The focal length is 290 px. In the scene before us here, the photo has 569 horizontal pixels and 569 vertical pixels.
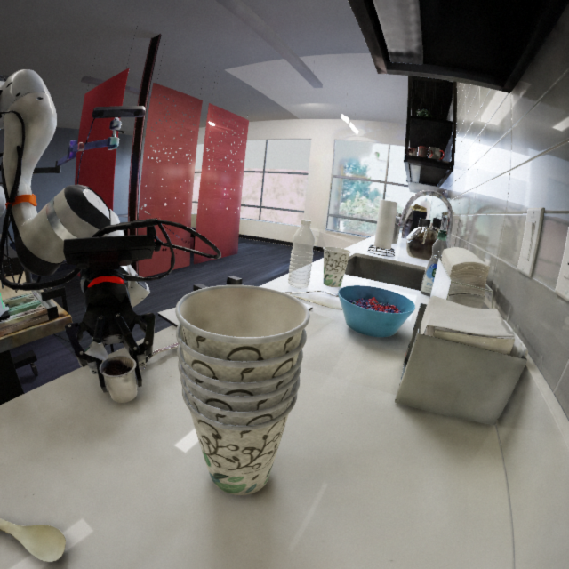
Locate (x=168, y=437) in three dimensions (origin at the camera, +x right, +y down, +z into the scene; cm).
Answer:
(-12.8, 16.9, 26.6)

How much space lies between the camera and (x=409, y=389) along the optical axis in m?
0.35

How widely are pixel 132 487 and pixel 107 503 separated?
0.03 m

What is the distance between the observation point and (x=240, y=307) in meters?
0.23

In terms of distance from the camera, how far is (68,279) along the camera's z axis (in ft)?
1.13

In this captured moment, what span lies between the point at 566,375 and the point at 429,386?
18.5 cm

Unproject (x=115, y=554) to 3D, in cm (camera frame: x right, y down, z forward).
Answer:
(-13.3, 21.3, 12.2)

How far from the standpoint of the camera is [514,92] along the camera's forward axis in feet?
1.26

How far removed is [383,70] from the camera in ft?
1.68

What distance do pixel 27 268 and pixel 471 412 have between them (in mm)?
719

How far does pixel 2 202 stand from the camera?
0.50 metres

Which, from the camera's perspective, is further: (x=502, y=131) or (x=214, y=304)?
(x=502, y=131)

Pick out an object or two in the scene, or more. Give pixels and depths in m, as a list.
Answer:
- coffee pod (125, 386): 0.297 m
- napkin holder (449, 384): 0.319 m
- clear water bottle (302, 263): 0.800 m
- stacked cup (268, 414): 0.172 m

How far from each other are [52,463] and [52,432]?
0.159 feet

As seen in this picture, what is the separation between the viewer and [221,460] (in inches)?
7.30

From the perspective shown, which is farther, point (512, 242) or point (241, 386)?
point (512, 242)

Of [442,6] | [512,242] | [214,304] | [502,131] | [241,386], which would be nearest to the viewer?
[241,386]

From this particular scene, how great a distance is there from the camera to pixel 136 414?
288 millimetres
